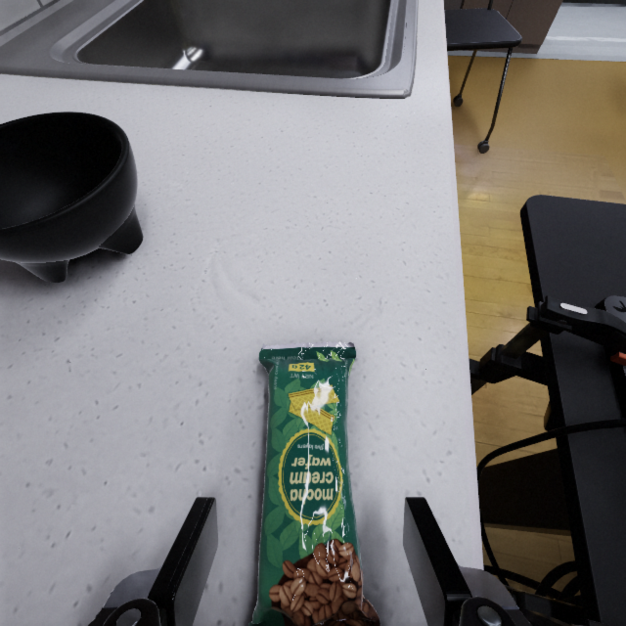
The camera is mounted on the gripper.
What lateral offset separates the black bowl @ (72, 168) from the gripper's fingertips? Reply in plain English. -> 18 cm left, more or less.
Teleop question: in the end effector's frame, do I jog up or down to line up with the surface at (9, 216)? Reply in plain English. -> Go up.
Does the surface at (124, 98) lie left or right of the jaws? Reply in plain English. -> Hmm, left.
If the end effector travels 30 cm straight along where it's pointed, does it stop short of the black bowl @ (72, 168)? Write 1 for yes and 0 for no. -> 0
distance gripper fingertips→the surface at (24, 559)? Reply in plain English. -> It measures 14 cm.
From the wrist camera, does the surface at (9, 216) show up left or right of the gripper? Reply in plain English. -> Left.
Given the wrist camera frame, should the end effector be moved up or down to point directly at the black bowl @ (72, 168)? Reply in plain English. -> Up.
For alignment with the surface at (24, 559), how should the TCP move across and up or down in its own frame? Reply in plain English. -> It's 13 cm left and 4 cm down.
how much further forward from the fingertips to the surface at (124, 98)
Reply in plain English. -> 28 cm or so.
